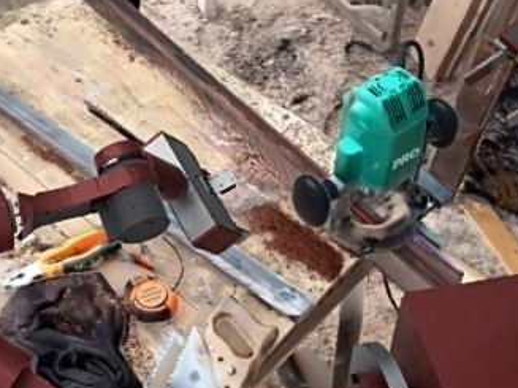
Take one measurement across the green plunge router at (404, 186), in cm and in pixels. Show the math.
Actual size ≈ 26.3 cm
Endpoints: (362, 258), (452, 106)
Size in the image = √((452 - 362)² + (258 - 106)²) = 177 px
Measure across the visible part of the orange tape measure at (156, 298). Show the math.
Actual size ≈ 6.9 cm
Endpoints: (152, 277), (162, 322)
Size in the image = √((162 - 152)² + (322 - 277)²) = 46 px
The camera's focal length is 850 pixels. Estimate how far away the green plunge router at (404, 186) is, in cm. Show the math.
Depth = focal length × actual size / size in the image = 850 × 26.3 / 177 = 126.3 cm
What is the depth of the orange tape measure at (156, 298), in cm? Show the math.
Depth = focal length × actual size / size in the image = 850 × 6.9 / 46 = 127.5 cm
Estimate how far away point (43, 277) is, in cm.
134.3
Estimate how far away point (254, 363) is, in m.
1.194
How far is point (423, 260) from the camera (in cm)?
126.9
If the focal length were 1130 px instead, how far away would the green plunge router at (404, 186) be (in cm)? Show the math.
Depth = focal length × actual size / size in the image = 1130 × 26.3 / 177 = 167.9 cm
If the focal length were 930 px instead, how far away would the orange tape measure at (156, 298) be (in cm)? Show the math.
Depth = focal length × actual size / size in the image = 930 × 6.9 / 46 = 139.5 cm
